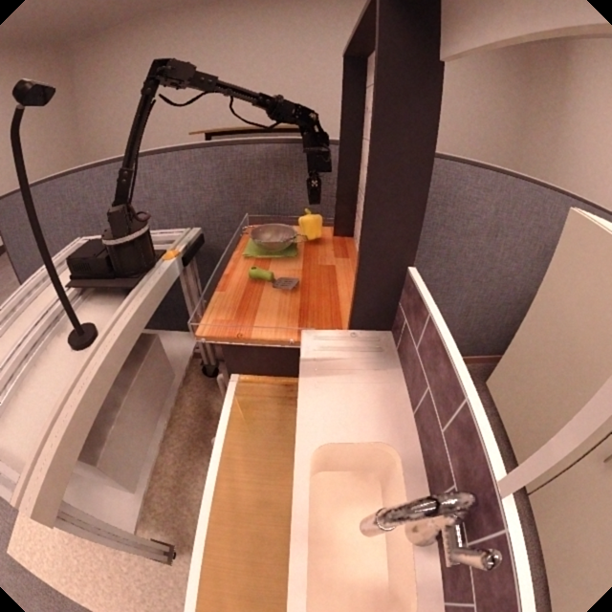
The camera depth at the silver metal wok @ (261, 238) is 58 cm.
The camera depth at the point at (42, 222) is 67 cm.
The camera depth at the yellow bell pepper @ (310, 229) is 57 cm.
The camera depth at the spatula @ (255, 272) is 46 cm.
The camera depth at the point at (583, 451) is 37 cm.
The camera depth at the point at (471, 507) is 10 cm.
Measured point to point, the yellow bell pepper @ (310, 229) and the silver metal wok @ (261, 238) are 10 cm apart.
The actual distance between the point at (471, 507) and the spatula @ (255, 272) is close to 43 cm.
